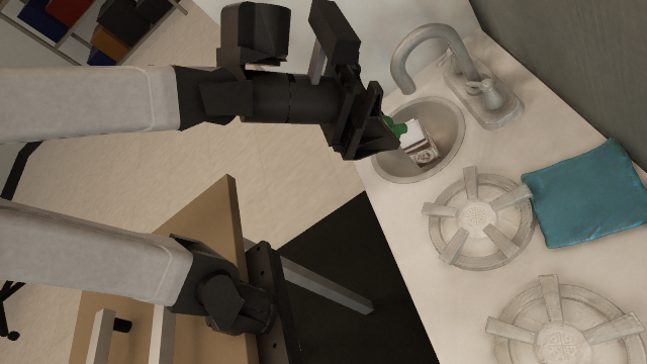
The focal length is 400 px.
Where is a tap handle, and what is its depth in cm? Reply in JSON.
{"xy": [494, 104], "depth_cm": 53.9}
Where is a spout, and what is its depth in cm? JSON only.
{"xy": [403, 86], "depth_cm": 54.2}
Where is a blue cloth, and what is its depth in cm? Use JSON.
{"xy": [569, 203], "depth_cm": 44.5}
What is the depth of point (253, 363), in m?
0.45
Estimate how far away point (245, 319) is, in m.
0.46
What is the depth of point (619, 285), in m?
0.39
